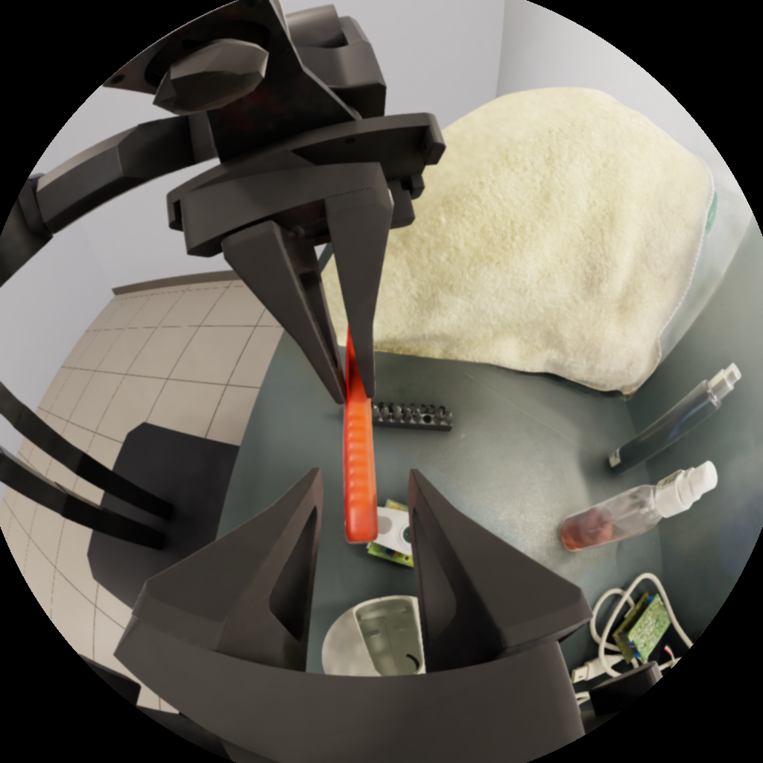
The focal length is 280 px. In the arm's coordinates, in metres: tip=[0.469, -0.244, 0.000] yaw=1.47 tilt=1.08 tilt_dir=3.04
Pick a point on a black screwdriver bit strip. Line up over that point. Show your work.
Black screwdriver bit strip: pixel (437, 418)
Spot straight below the gripper: (366, 490)
Error right in the image ≈ 0.054 m
Error up in the image ≈ 0.078 m
Image right, in the arm's axes = (cos(yaw), sin(yaw)) = (cos(1.47), sin(1.47)) = (0.101, 0.995)
Image up, in the arm's axes = (-sin(yaw), cos(yaw)) = (-0.995, 0.101)
Move = error right × image right + error up × image up = 0.054 × (0.101, 0.995) + 0.078 × (-0.995, 0.101) = (-0.072, 0.062) m
New position = tip + move = (0.469, -0.244) + (-0.072, 0.062) = (0.397, -0.182) m
Distance to move = √((-0.072)² + 0.062²) = 0.095 m
Lined up before the move (within 0.02 m)? 0.095 ≥ 0.02, so no
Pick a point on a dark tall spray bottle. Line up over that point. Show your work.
Dark tall spray bottle: pixel (683, 416)
Spot straight below the gripper: (366, 490)
Error right in the image ≈ 0.230 m
Error up in the image ≈ 0.015 m
Image right, in the arm's axes = (cos(yaw), sin(yaw)) = (cos(1.47), sin(1.47)) = (0.101, 0.995)
Image up, in the arm's axes = (-sin(yaw), cos(yaw)) = (-0.995, 0.101)
Move = error right × image right + error up × image up = 0.230 × (0.101, 0.995) + 0.015 × (-0.995, 0.101) = (0.008, 0.230) m
New position = tip + move = (0.469, -0.244) + (0.008, 0.230) = (0.477, -0.014) m
Distance to move = √(0.008² + 0.230²) = 0.230 m
Lined up before the move (within 0.02 m)? 0.230 ≥ 0.02, so no
